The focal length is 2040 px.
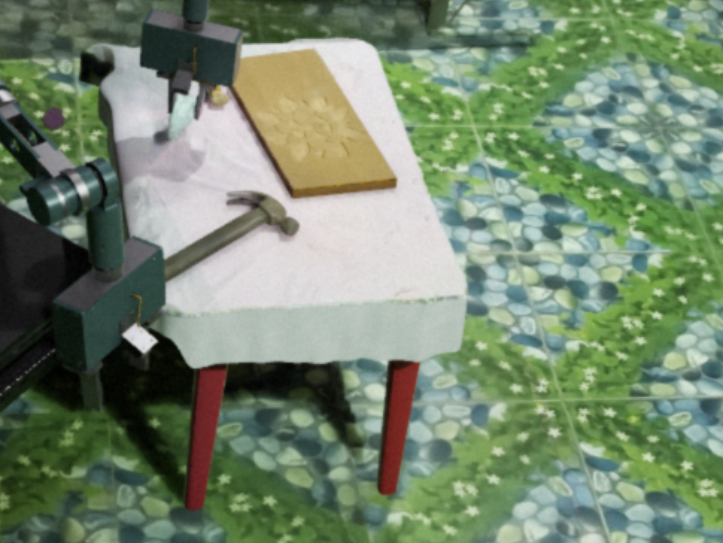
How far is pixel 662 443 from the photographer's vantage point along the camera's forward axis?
11.663 feet

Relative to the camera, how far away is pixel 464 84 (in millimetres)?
4313

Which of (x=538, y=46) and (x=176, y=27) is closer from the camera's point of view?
(x=176, y=27)

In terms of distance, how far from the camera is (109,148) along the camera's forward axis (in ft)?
10.93

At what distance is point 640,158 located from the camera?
4.19 m

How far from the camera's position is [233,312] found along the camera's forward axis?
2982mm

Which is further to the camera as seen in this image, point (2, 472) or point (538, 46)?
point (538, 46)

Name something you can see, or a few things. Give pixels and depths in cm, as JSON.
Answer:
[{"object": "carved wooden board", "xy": [316, 127], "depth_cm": 331.1}]

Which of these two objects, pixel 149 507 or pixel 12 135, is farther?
pixel 149 507

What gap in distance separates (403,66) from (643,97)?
51.9cm

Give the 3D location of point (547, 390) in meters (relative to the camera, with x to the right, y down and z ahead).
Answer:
(0.331, 0.211, 3.622)

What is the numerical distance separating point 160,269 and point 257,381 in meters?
1.20

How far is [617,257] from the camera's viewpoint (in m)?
3.93

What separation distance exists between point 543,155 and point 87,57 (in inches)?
42.98

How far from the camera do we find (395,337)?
3.09 meters

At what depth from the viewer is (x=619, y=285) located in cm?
387.0

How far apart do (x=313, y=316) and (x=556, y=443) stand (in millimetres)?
685

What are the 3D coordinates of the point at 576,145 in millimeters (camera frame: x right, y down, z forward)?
(442, -259, 4197)
